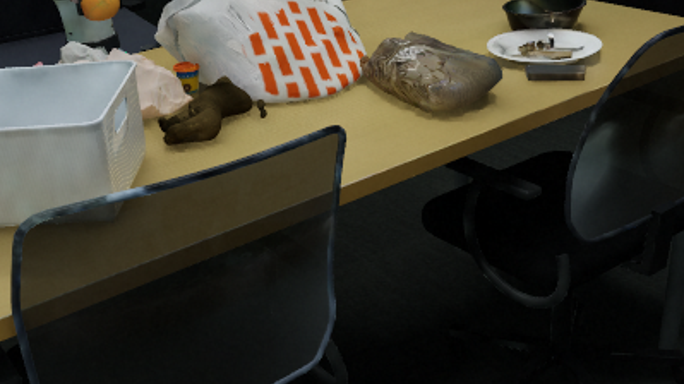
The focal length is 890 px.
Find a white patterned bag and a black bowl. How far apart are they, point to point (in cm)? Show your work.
White patterned bag: at (275, 57), depth ~ 167.5 cm
Black bowl: at (551, 18), depth ~ 188.8 cm
Offset across the image ~ 58.7 cm
Depth offset = 188.8 - 167.5 = 21.3 cm
Straight-line distance = sqrt(offset across the image**2 + depth offset**2) = sqrt(58.7**2 + 21.3**2) = 62.4 cm
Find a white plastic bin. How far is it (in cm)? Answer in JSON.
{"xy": [12, 144], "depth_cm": 120.7}
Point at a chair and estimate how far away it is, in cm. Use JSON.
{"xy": [175, 336], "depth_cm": 120.8}
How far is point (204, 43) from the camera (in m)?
1.706
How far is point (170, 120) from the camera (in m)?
1.531
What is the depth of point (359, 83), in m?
1.752
